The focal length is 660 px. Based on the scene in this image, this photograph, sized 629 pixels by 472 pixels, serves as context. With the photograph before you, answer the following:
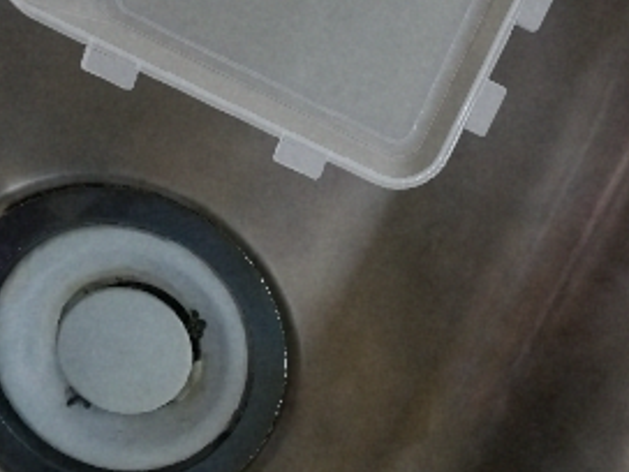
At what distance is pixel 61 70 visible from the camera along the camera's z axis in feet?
1.099

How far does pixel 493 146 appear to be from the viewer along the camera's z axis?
312 mm

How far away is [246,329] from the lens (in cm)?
36.3

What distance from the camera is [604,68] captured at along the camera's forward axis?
298 mm

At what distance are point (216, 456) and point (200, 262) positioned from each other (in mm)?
110

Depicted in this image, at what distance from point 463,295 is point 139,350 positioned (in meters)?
0.181

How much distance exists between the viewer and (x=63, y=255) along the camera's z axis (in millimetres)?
372

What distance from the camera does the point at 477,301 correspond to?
1.043 feet

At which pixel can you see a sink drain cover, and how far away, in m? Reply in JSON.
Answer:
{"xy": [98, 392], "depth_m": 0.379}

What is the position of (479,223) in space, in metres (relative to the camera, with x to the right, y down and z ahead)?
(0.081, -0.005, 0.316)

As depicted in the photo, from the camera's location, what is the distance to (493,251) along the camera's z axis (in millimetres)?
315

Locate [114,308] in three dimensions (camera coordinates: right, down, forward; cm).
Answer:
(-10.7, 4.2, 37.1)

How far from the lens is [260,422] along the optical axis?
35.8cm

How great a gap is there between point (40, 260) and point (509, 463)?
0.267 meters

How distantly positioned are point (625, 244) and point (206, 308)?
0.223 meters
